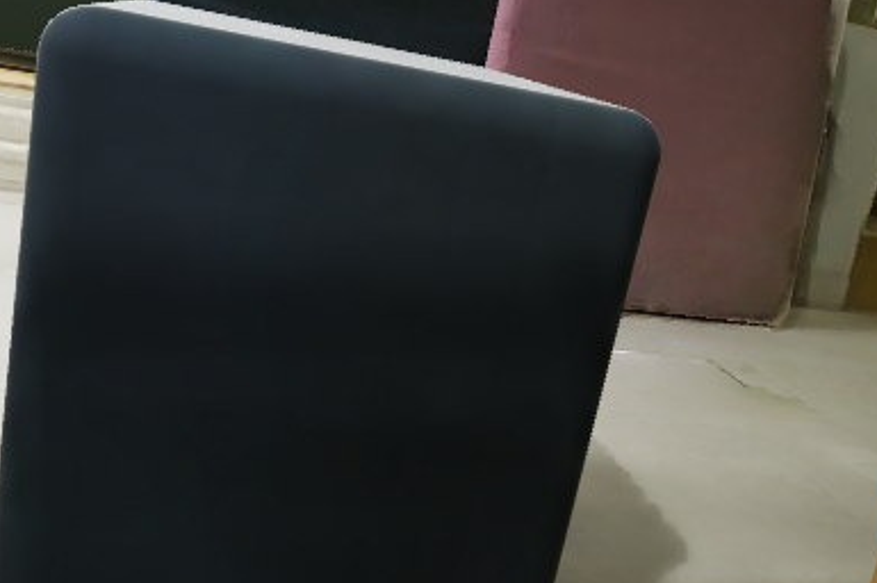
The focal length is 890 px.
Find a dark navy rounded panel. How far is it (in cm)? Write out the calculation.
Position in the image: (335, 483)
Endpoints: (23, 203), (635, 261)
Span in pixels = √((635 − 23)² + (261 − 203)²) = 615 px
Real span ≈ 38.7 cm
Depth = focal length × real span ÷ span in pixels = 890 × 38.7 ÷ 615 = 56.0 cm
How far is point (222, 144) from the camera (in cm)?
52.5
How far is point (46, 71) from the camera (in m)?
0.50
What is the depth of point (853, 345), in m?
1.94
